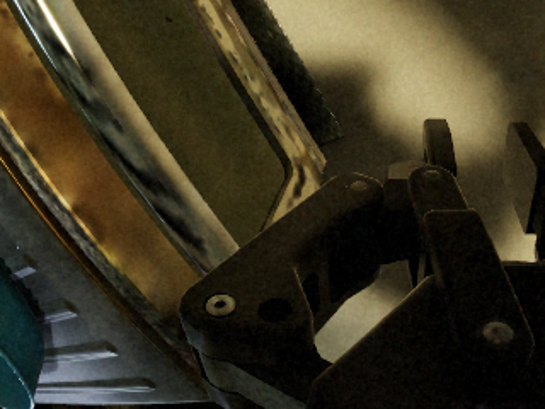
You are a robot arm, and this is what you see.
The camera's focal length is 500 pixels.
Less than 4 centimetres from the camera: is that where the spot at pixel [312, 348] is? no
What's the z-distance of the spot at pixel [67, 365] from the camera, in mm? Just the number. 267
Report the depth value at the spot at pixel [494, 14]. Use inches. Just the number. 12.5
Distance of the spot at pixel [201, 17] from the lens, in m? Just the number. 0.298
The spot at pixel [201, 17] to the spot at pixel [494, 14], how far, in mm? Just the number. 209
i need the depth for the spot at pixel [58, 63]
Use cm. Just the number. 15.8
